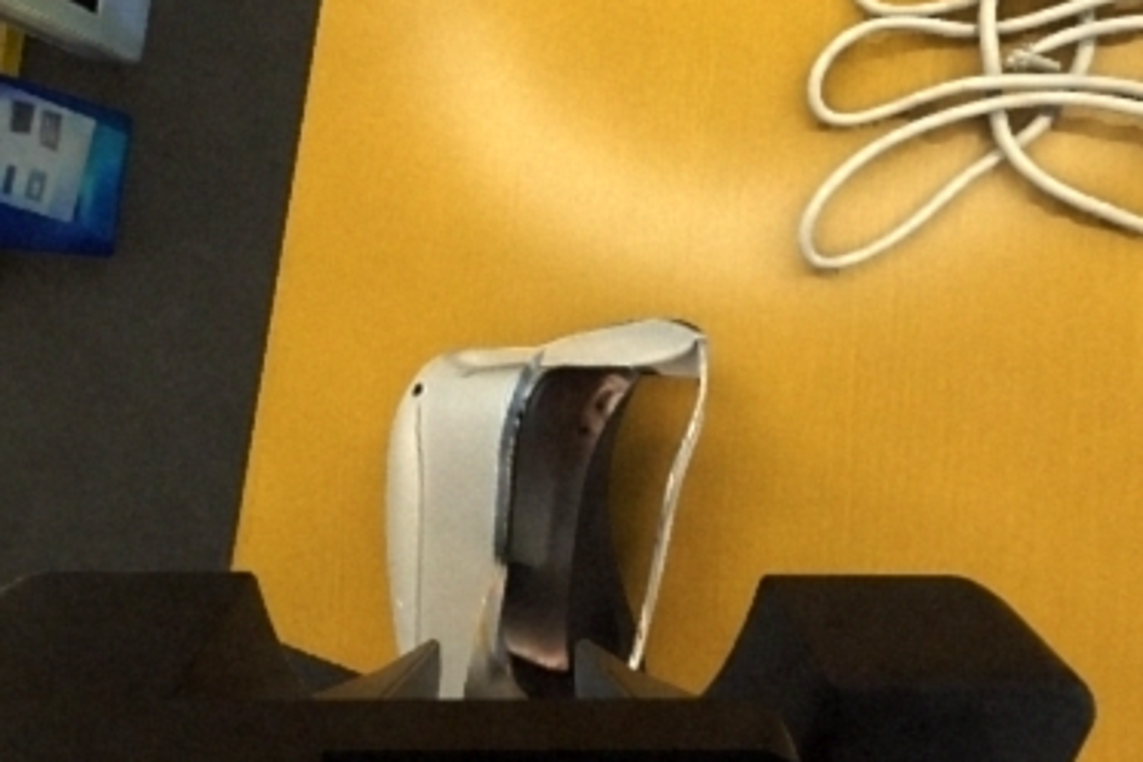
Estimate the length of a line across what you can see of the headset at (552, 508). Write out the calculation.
Physical size ≈ 12.4 cm
Edges: (387, 508), (675, 508)
Apparent size = 675 − 387 = 288 px
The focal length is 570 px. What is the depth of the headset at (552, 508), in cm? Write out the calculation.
Depth = focal length × physical size ÷ apparent size = 570 × 12.4 ÷ 288 = 24.5 cm
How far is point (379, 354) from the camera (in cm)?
37.0
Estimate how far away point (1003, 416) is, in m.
0.277
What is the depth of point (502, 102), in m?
0.352
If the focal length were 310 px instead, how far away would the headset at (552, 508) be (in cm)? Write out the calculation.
Depth = focal length × physical size ÷ apparent size = 310 × 12.4 ÷ 288 = 13.3 cm
